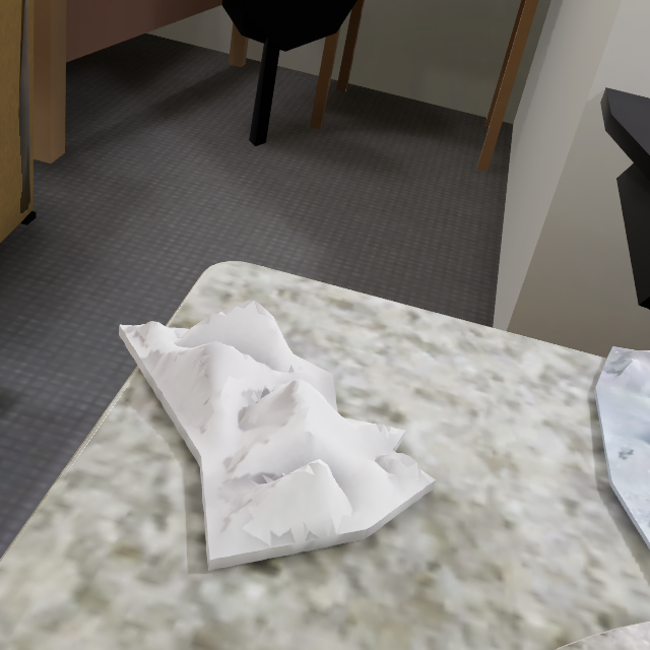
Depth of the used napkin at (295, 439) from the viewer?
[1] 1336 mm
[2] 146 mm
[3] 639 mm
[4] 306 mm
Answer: [4]
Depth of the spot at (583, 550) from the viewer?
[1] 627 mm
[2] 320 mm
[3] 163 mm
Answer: [2]
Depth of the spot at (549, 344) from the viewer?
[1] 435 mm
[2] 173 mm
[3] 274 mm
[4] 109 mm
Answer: [1]
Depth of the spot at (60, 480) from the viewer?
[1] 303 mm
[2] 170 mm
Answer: [1]
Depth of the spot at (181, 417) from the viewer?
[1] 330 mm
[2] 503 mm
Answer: [1]
